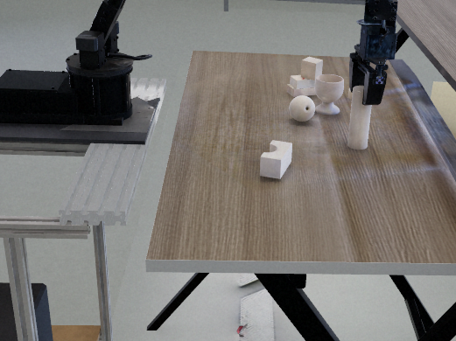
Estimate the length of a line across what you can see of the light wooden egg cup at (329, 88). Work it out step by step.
Physical size ≈ 7.2 cm
Edges: (329, 74), (329, 115)
Apparent size = 115 - 74 = 41 px
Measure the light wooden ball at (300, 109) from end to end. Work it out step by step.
Physical size ≈ 4.1 cm
Edges: (293, 117), (311, 99)
Apparent size = sqrt((311 - 293)^2 + (117 - 99)^2) = 25 px
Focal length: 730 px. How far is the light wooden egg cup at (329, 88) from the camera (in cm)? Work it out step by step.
Depth = focal length * physical size / apparent size = 730 * 7.2 / 41 = 128.2 cm
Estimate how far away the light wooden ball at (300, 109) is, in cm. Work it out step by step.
Depth = focal length * physical size / apparent size = 730 * 4.1 / 25 = 119.7 cm
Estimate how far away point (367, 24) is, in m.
1.019
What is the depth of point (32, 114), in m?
1.078
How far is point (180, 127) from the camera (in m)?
1.141
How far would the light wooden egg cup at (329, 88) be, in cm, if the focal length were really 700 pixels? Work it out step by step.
Depth = focal length * physical size / apparent size = 700 * 7.2 / 41 = 122.9 cm
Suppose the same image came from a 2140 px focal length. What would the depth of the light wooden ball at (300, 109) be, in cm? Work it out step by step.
Depth = focal length * physical size / apparent size = 2140 * 4.1 / 25 = 351.0 cm
